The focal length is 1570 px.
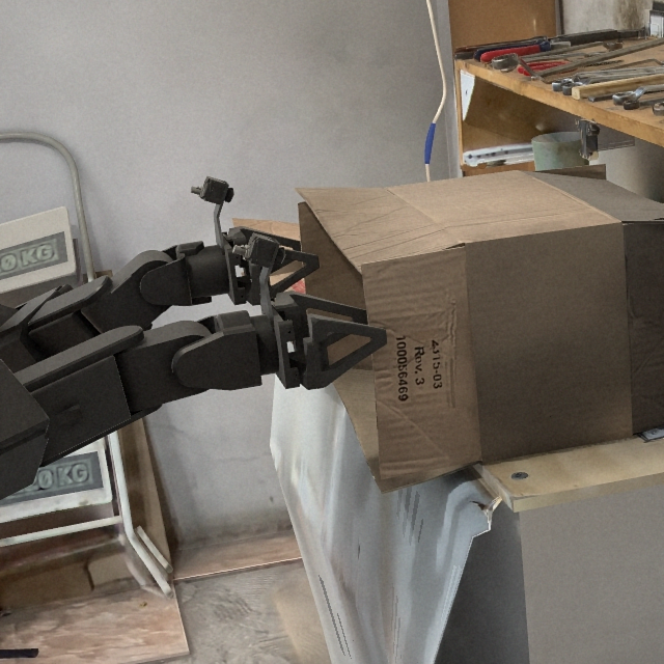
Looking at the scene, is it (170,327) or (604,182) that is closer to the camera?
(170,327)

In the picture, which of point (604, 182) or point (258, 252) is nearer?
point (258, 252)

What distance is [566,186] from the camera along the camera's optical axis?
68.75 inches

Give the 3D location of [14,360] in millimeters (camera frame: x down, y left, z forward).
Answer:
(34, 378, 1866)

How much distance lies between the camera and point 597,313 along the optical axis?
5.090 ft

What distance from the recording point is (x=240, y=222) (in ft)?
8.049

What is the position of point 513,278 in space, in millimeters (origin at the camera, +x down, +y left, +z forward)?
(-52, -176, 1524)

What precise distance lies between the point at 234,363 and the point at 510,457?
0.311 m

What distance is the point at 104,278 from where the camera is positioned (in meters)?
1.748

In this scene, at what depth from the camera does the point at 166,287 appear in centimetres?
173.3

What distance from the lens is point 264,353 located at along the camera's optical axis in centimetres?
145.5

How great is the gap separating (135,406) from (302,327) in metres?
0.190

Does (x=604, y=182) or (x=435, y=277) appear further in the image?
(x=604, y=182)

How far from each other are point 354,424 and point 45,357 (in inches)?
16.24

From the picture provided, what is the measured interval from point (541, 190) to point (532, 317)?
0.715 feet

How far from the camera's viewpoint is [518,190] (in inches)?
67.43

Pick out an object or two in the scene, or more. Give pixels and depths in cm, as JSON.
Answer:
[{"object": "black metal hardware", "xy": [590, 139], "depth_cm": 192.9}]

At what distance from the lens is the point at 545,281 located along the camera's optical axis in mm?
1532
